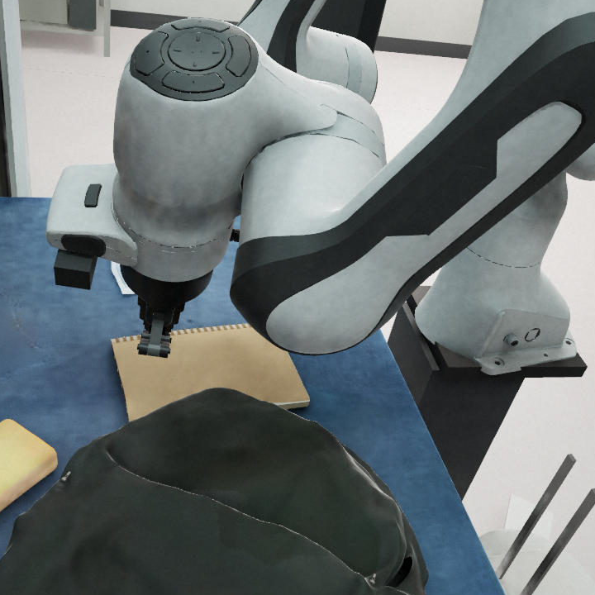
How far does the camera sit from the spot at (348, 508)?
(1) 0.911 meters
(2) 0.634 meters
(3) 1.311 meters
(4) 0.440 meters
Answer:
2
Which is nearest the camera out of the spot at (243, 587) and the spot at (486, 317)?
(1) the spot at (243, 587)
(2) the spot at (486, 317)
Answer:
1
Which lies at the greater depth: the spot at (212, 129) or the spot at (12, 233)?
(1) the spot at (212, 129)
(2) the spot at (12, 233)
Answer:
2
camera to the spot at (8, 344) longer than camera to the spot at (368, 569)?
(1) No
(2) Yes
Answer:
2
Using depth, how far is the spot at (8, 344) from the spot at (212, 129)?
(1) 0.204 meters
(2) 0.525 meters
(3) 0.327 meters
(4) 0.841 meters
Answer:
2
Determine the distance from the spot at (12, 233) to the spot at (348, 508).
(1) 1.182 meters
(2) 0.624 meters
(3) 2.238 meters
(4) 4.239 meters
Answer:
2
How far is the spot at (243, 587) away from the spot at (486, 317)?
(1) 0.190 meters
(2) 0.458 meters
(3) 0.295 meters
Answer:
2
